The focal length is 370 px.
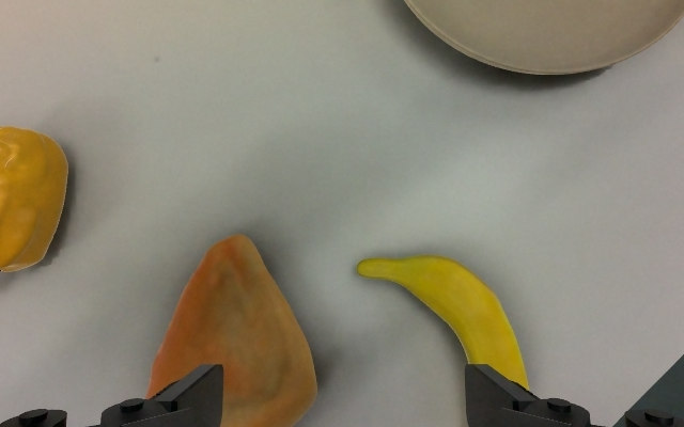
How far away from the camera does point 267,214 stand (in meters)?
0.246

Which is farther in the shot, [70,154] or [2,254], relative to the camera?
[70,154]

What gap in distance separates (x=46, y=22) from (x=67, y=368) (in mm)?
236

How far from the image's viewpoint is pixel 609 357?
0.786 ft

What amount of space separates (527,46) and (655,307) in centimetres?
19.5

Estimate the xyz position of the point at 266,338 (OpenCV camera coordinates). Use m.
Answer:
(-0.042, 0.070, 0.205)

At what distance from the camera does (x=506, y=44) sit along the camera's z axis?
0.836ft

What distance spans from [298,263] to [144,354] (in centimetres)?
11.4

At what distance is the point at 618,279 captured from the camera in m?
0.245

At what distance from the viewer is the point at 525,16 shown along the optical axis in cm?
25.7

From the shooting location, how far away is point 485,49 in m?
0.252

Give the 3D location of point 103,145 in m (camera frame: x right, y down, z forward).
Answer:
(-0.162, -0.046, 0.249)

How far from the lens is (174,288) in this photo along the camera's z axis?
0.240m

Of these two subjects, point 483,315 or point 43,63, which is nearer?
point 483,315

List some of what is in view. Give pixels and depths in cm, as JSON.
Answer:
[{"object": "yellow banana", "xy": [498, 343], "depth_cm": 20.9}]

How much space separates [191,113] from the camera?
0.828 feet

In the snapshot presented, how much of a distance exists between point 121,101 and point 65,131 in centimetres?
4.2

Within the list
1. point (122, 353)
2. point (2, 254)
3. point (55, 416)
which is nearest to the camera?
point (55, 416)
